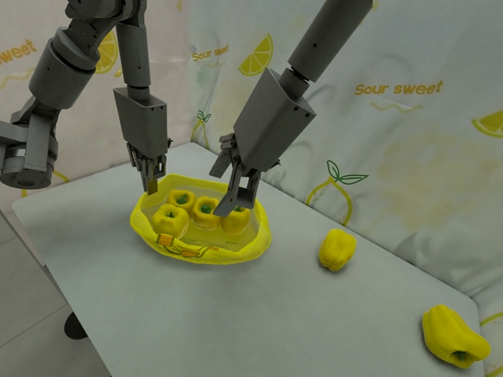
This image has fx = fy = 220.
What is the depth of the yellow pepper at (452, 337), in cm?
38.0
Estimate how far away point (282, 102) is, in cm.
22.6
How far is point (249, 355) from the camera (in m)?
0.357
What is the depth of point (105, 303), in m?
0.390
